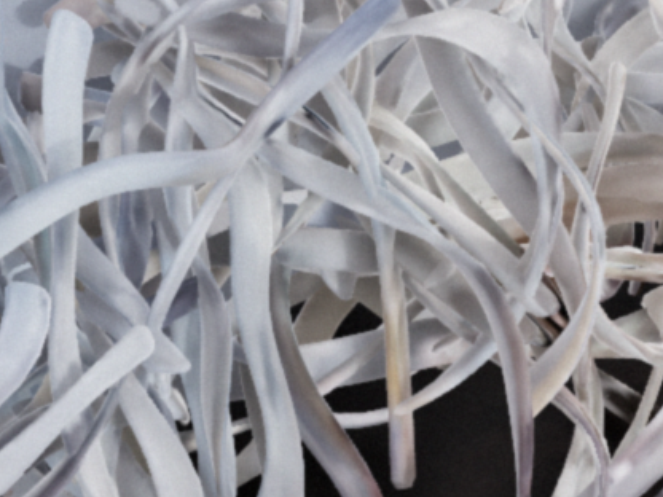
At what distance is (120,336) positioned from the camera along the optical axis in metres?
0.414

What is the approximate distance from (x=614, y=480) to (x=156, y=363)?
0.086 meters

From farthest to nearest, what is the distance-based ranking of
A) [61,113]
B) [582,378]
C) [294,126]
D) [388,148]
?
[388,148]
[294,126]
[582,378]
[61,113]

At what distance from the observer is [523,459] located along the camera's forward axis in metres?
0.408

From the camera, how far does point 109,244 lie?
433 mm

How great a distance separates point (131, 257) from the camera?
0.439 meters

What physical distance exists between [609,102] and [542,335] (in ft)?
0.161

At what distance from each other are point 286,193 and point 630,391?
0.282ft

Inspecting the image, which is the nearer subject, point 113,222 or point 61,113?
point 61,113

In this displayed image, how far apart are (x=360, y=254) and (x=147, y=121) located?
0.052 metres

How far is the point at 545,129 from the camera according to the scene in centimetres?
41.0

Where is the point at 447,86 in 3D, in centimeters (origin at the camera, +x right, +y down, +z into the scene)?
(2.3, -3.2, 43.6)

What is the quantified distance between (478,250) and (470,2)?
0.105 metres

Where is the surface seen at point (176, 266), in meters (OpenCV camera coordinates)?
(-0.030, 0.004, 0.416)

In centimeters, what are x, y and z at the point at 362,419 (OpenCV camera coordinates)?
(0.6, 3.4, 44.0)

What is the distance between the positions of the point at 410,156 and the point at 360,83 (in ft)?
0.117

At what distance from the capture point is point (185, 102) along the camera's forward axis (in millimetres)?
442

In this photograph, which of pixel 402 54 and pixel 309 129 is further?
pixel 402 54

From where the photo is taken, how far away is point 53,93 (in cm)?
39.7

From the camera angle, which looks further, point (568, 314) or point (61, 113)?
point (568, 314)

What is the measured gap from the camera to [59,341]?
39.7cm

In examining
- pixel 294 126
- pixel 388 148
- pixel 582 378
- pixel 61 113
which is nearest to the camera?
pixel 61 113

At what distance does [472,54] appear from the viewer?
0.416m
